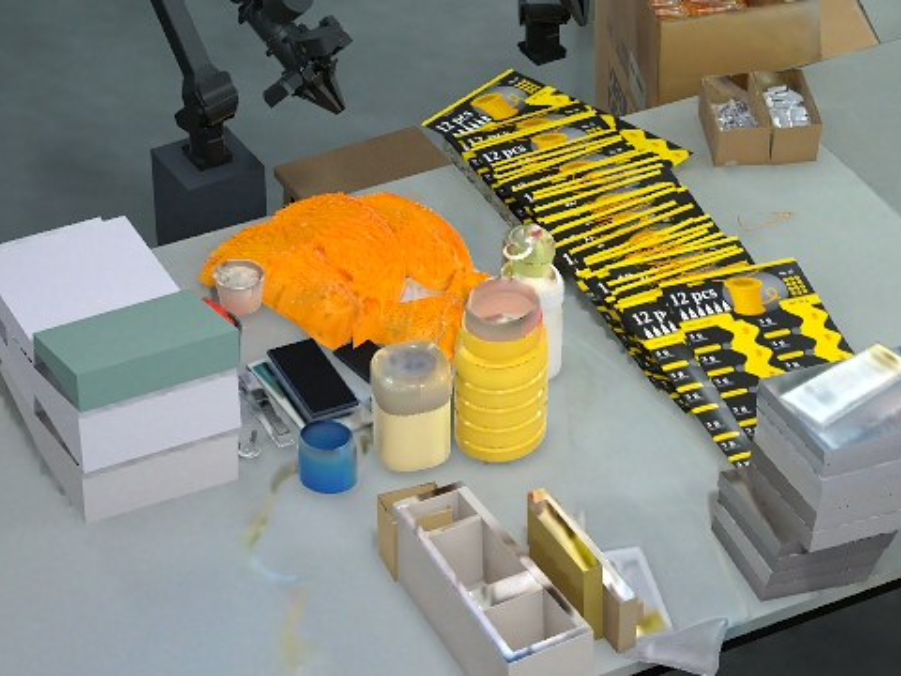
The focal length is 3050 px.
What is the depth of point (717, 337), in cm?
459.0
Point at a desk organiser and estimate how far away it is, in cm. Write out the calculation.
Pixel: (453, 571)
Edges: (439, 637), (529, 558)
Apparent size = √((529 - 439)² + (637 - 558)²) = 120 px
True size ≈ 16.5 cm
Depth = focal length × true size / apparent size = 3050 × 16.5 / 120 = 419.4 cm
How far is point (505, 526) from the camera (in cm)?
429.0
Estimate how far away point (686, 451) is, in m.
4.430
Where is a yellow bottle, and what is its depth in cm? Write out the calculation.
Pixel: (498, 376)
Edges: (454, 385), (548, 385)
Apparent size = 548 - 454 = 94 px
True size ≈ 13.5 cm
Depth = focal length × true size / apparent size = 3050 × 13.5 / 94 = 438.0 cm
